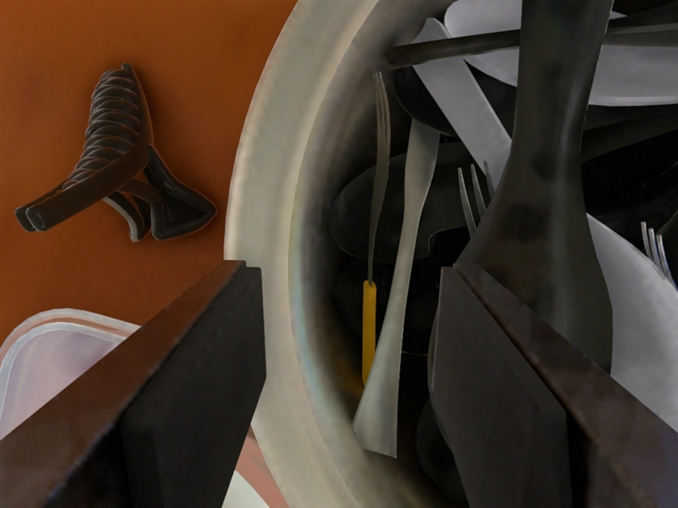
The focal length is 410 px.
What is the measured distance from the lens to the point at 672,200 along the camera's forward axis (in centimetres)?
15.2

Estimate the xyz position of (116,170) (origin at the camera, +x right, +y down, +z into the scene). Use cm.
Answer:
(-8.2, -3.1, 15.1)

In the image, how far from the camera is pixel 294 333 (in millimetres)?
112

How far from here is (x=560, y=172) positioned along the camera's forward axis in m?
0.115

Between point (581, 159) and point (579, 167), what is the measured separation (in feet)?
0.144

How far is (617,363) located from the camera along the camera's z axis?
0.402 ft

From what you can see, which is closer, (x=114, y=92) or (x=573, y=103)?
(x=573, y=103)

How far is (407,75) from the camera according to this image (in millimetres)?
166

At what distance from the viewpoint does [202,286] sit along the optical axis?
6.0 cm

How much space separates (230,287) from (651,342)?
11.8 cm

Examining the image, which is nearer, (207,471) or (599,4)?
(207,471)

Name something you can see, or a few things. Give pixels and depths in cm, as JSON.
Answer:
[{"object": "black hair clip", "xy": [116, 172], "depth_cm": 15.0}, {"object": "yellow handled fork", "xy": [367, 291], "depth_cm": 15.6}, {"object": "utensil", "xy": [381, 382], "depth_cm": 14.2}]

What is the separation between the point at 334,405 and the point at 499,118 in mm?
123

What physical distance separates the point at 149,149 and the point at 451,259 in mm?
132

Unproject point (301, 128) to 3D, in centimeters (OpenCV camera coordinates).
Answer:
(-1.0, -3.3, 10.6)

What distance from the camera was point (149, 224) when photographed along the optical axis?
0.197 metres

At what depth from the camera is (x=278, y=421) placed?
0.110m

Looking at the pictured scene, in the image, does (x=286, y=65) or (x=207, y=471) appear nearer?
(x=207, y=471)
